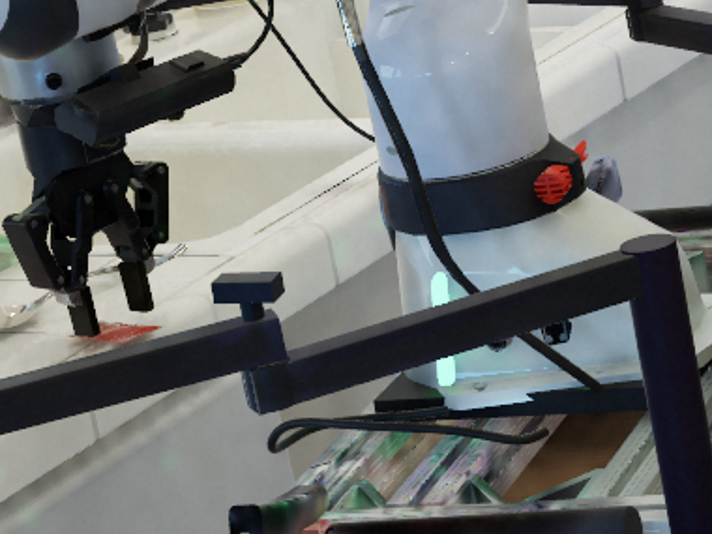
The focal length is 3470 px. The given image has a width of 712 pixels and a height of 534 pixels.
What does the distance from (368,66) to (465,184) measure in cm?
12.6

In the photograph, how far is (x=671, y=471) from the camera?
6.415 feet

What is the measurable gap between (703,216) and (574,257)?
0.345 metres

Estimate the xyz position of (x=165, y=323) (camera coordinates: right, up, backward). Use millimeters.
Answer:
(-137, -41, -2512)

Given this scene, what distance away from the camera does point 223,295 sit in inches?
72.76

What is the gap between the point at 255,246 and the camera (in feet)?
8.727

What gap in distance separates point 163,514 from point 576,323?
43.8 centimetres

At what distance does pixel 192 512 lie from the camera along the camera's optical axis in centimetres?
252.0

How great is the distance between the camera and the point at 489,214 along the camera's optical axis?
85.90 inches

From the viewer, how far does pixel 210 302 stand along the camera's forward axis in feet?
8.373

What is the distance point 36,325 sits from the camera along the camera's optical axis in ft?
8.437

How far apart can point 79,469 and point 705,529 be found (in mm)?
608

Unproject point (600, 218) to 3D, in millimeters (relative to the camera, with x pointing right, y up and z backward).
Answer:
(155, 31, -2206)

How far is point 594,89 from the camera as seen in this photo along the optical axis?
3005 mm

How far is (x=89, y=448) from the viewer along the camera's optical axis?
8.087ft

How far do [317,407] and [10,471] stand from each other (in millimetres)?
391

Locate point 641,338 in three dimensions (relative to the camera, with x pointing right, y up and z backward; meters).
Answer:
(0.160, -0.040, -1.936)
